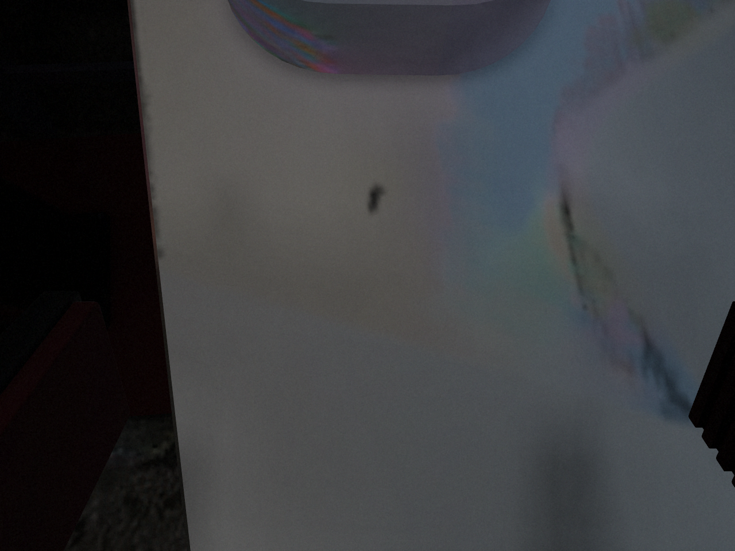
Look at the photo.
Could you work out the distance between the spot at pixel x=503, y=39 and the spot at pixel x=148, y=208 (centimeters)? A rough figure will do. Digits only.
91
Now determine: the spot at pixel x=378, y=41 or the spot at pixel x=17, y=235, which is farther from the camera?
spot at pixel x=17, y=235
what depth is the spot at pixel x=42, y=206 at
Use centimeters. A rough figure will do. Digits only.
79
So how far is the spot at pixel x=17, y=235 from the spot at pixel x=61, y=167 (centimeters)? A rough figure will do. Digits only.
29
